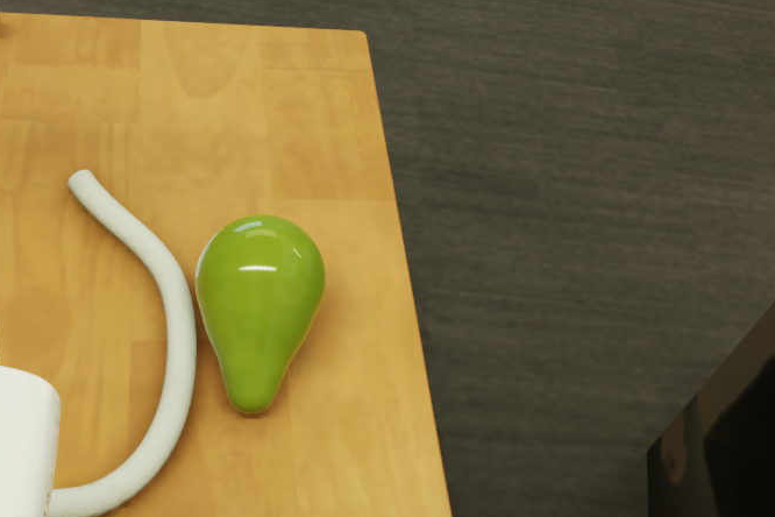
The real width of the green fruit seen at (272, 306) is roughly 5.9cm.
From the green fruit seen at (272, 306) to the white rope seen at (142, 461) it is 8.8cm.
